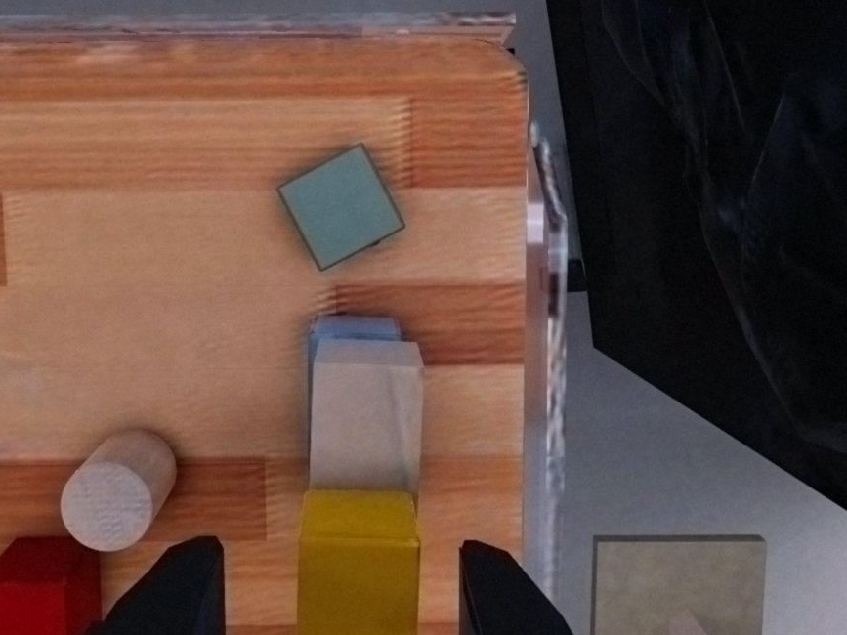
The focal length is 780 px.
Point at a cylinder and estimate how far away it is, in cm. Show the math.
Position in the image: (143, 482)
Opposite edges: (76, 539), (166, 443)
Size in pixels = √((166 - 76)² + (539 - 443)²) = 132 px
True size ≈ 4.0 cm
Distance from the camera = focal length × true size / size in pixels = 780 × 4.0 / 132 = 23.6 cm
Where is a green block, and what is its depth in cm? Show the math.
Position in the image: (356, 216)
Opposite edges: (318, 164), (363, 250)
Size in pixels = √((363 - 318)² + (250 - 164)²) = 97 px
True size ≈ 2.8 cm
Distance from the camera = focal length × true size / size in pixels = 780 × 2.8 / 97 = 22.5 cm
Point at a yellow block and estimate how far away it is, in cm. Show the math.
Position in the image: (342, 582)
Opposite edges: (297, 576), (419, 579)
Size in pixels = √((419 - 297)² + (579 - 576)²) = 122 px
True size ≈ 2.8 cm
Distance from the camera = focal length × true size / size in pixels = 780 × 2.8 / 122 = 17.9 cm
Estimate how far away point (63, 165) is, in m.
0.255
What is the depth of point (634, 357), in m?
0.679
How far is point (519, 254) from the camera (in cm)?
26.0
